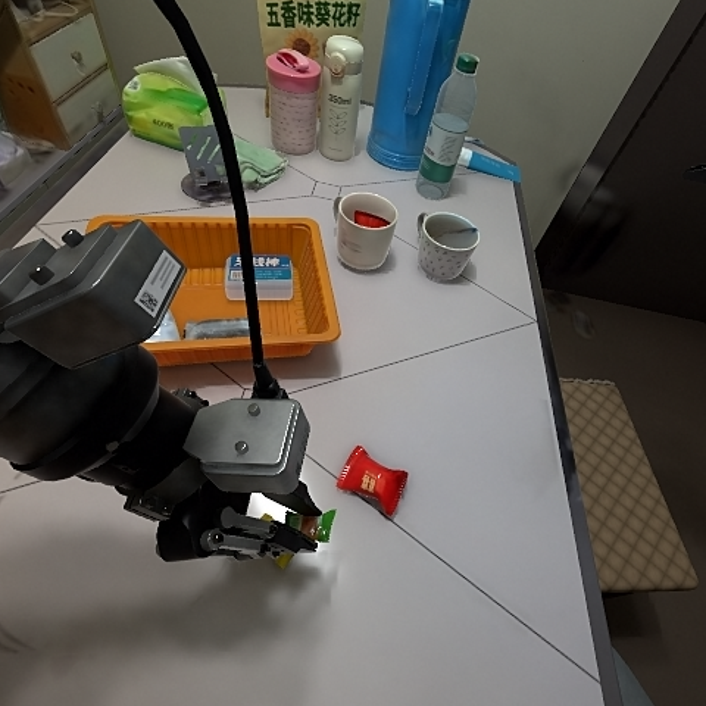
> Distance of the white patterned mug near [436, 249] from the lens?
57.8 cm.
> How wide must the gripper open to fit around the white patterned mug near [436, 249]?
8.1 cm.
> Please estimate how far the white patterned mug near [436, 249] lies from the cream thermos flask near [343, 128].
31.1 cm.
